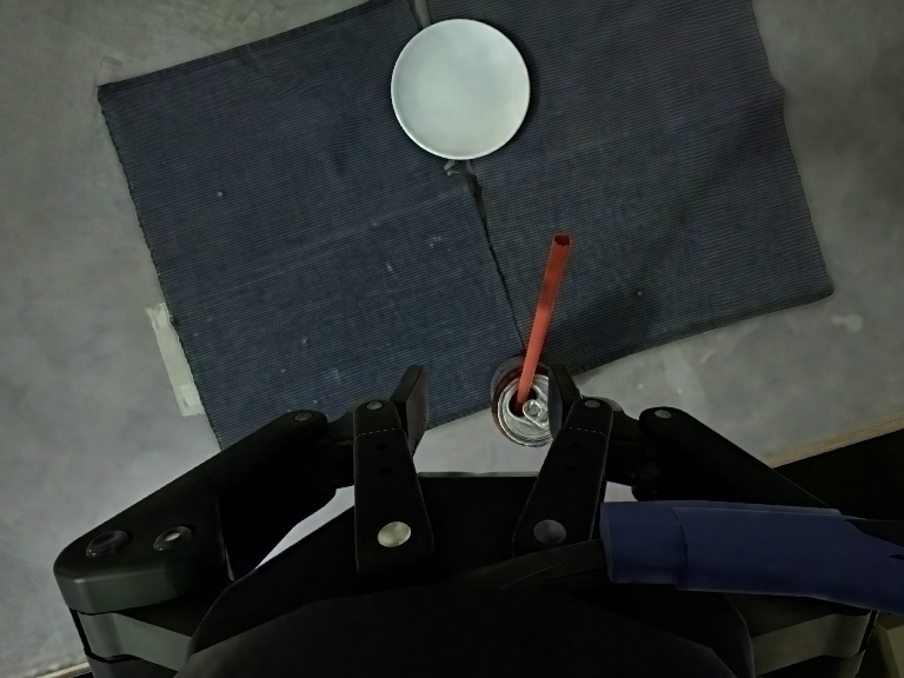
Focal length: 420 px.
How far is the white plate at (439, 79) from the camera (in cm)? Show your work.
Actual size: about 14.0 cm
Edges: (460, 18), (460, 159)
Size in the image = 159 - 18 = 141 px
Distance from the camera = focal length * actual size / size in the image = 420 * 14.0 / 141 = 41.7 cm
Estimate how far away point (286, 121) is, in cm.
42.7
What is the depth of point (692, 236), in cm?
43.8
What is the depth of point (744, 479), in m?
0.09
